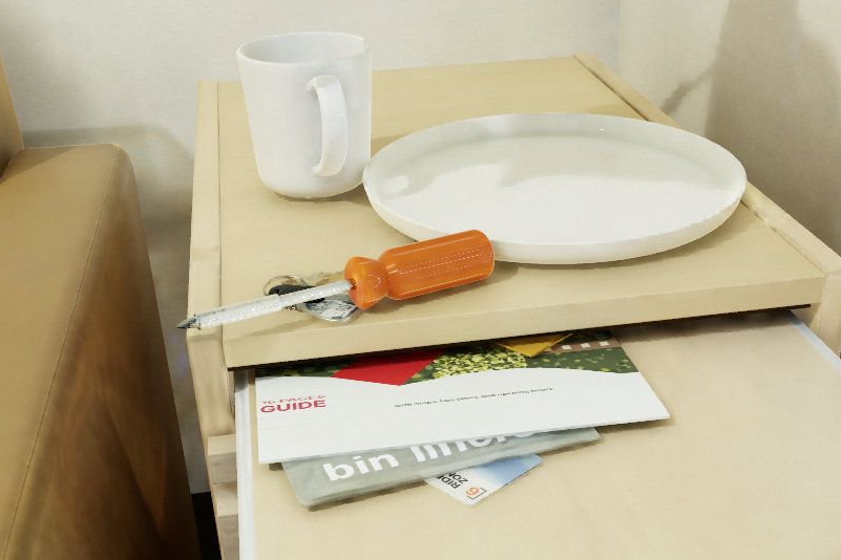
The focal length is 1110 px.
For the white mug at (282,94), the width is 8.4 cm.
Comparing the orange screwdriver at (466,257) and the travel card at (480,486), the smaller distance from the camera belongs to the travel card.
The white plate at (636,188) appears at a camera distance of 77.6 cm.
